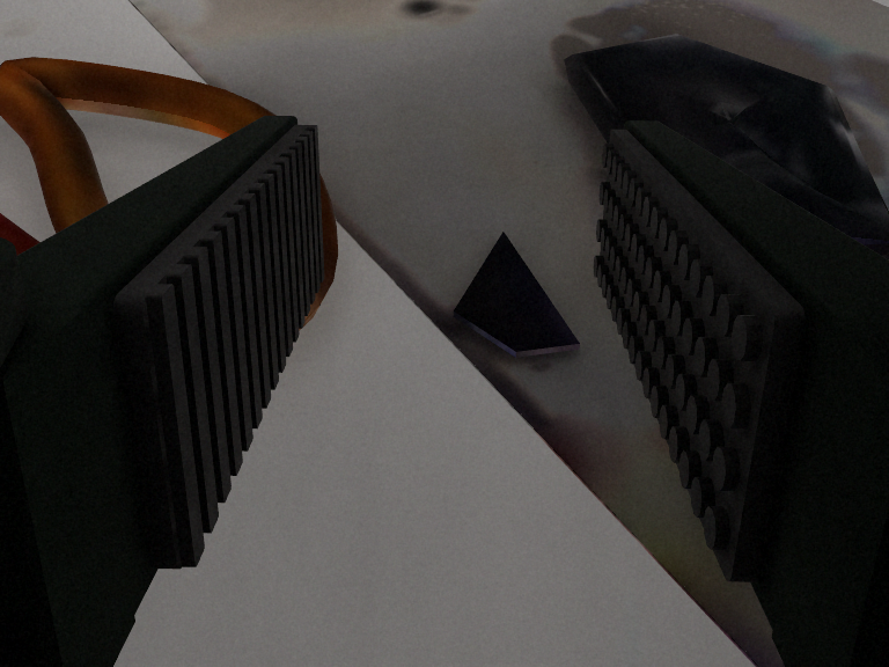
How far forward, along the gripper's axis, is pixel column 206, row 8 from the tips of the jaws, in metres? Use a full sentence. The remaining forward travel before the fingers are even with pixel column 206, row 8 is 0.143 m.
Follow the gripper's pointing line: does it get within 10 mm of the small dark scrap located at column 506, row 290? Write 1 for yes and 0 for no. 0
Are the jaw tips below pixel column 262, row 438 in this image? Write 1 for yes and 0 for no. 0.
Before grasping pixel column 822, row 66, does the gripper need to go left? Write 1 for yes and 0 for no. 0
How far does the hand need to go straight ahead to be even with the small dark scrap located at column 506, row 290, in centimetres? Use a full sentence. Depth-wise, along the approach, the small dark scrap located at column 506, row 290 lies in front of the fingers by 3.3 cm.
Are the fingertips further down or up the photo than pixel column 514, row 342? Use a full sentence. The fingertips are further up in the photo.
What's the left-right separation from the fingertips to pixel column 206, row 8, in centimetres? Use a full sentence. For the fingers to line up with pixel column 206, row 8, the hand should shift 7.2 cm left.
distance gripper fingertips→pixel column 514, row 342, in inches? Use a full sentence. Right now, pixel column 514, row 342 is 1.5 in from the gripper tips.
